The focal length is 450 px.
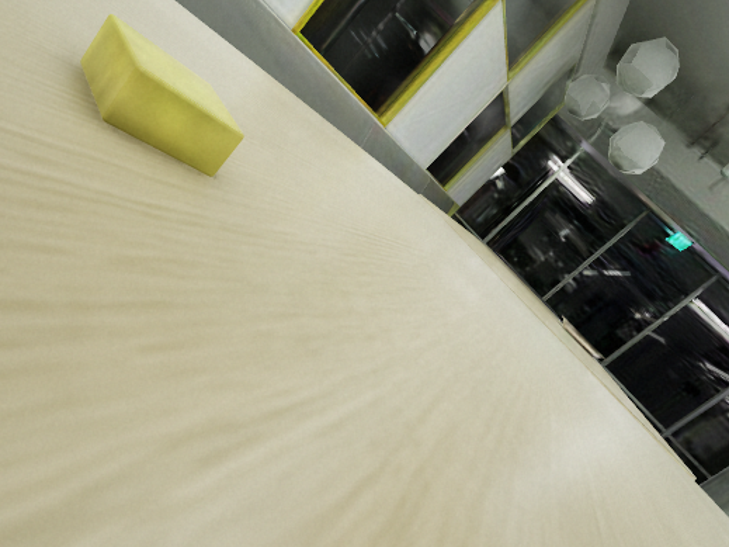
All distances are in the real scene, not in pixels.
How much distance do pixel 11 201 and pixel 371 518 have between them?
2.91 inches

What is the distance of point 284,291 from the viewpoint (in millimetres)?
114

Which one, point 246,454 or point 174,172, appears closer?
point 246,454

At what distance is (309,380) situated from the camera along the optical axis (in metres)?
0.091

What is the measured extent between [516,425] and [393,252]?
0.394 feet

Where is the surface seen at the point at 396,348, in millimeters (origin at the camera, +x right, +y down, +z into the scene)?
(10, 24, 145)

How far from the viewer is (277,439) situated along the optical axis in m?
0.071

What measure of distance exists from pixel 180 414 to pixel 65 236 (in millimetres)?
34

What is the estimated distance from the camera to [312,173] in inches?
10.18

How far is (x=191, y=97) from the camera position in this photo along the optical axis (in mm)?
119

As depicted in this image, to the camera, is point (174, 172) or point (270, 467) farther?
point (174, 172)

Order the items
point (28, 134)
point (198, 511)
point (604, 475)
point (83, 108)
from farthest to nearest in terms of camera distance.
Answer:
1. point (604, 475)
2. point (83, 108)
3. point (28, 134)
4. point (198, 511)

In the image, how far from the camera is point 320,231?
182mm

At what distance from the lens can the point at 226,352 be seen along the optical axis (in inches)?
3.08

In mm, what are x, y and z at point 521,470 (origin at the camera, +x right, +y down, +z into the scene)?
(52, 65, 147)

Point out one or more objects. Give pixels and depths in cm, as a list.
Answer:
- yellow block [160,118]: 11.6 cm

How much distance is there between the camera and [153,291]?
3.00 inches

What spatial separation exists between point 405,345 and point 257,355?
7.8 cm
